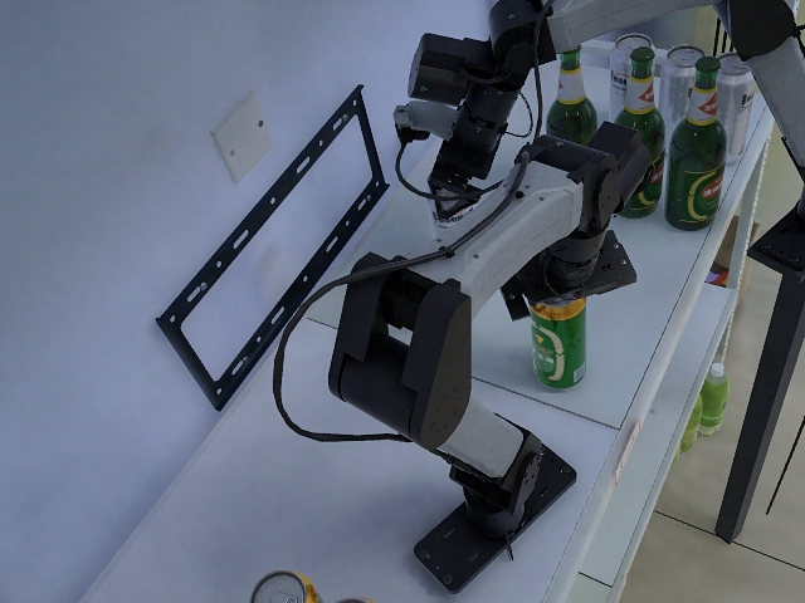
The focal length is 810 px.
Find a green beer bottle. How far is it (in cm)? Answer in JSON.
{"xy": [689, 160], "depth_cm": 107.3}
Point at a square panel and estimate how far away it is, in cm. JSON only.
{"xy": [249, 141], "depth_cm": 102.2}
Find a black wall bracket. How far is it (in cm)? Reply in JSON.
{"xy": [369, 195], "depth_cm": 132.2}
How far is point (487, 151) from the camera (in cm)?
100.4
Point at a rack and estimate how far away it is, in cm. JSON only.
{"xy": [585, 528], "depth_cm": 91.2}
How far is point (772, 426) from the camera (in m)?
1.499
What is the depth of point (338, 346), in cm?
60.8
